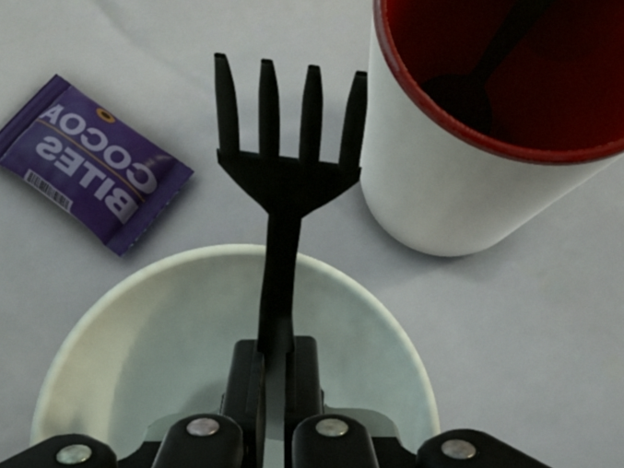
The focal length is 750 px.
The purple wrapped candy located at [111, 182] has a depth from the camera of 0.28 m.
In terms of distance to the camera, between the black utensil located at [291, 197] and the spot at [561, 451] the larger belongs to the spot at [561, 451].
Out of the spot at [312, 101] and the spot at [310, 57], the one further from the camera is the spot at [310, 57].
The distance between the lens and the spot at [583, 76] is 0.25 m.
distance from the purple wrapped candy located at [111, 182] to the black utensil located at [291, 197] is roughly 0.17 m
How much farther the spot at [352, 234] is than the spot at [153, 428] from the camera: 0.17 m.
